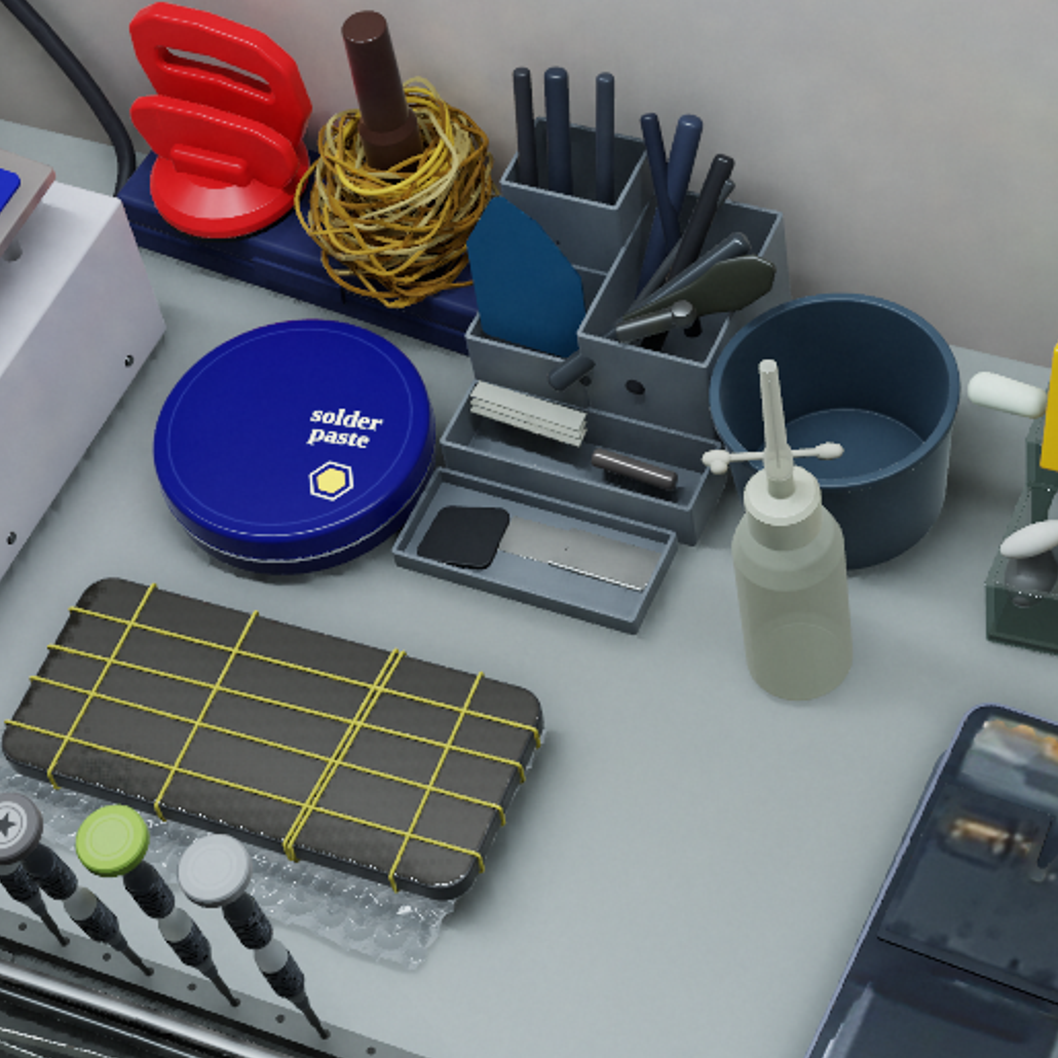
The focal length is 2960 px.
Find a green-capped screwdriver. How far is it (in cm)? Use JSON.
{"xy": [114, 839], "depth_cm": 77.4}
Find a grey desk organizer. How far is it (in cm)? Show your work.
Location: (549, 413)
Edges: (538, 607), (663, 140)
Apparent size = sqrt((663 - 538)^2 + (607 - 140)^2) = 483 px
Real size ≈ 15.4 cm
Depth = focal length * real size / apparent size = 2960 * 15.4 / 483 = 94.4 cm
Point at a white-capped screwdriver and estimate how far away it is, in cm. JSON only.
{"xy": [206, 861], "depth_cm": 76.5}
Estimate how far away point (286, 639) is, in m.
0.93
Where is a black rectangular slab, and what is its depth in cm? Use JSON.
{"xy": [245, 728], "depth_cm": 91.5}
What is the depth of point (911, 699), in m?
0.91
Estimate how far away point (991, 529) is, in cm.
93.9
